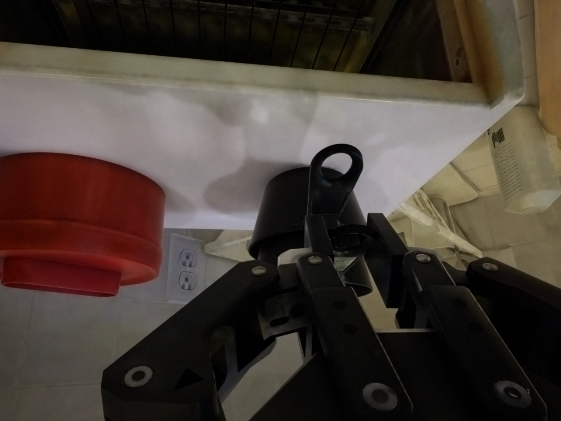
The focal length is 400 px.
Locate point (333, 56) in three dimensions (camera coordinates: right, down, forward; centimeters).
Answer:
(5.5, -16.2, 41.8)

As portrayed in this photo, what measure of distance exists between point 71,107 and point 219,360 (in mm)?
156

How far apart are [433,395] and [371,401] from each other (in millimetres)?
18

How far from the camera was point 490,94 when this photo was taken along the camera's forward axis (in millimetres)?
209

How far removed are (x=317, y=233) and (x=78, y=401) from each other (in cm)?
50.0

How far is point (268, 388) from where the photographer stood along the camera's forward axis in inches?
29.70

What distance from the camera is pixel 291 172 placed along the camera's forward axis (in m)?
0.263

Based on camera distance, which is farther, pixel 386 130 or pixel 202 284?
pixel 202 284

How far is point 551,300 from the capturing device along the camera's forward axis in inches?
4.18

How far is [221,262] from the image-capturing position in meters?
0.745

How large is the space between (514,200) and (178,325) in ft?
1.840

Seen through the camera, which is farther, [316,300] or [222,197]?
[222,197]

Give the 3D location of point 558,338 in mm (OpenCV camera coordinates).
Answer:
(73, 33, 104)

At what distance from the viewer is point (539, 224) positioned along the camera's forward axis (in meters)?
0.761

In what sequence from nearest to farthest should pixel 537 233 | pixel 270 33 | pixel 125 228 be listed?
pixel 125 228 < pixel 270 33 < pixel 537 233

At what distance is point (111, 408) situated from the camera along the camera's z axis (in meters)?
0.079

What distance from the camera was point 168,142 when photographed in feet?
0.756

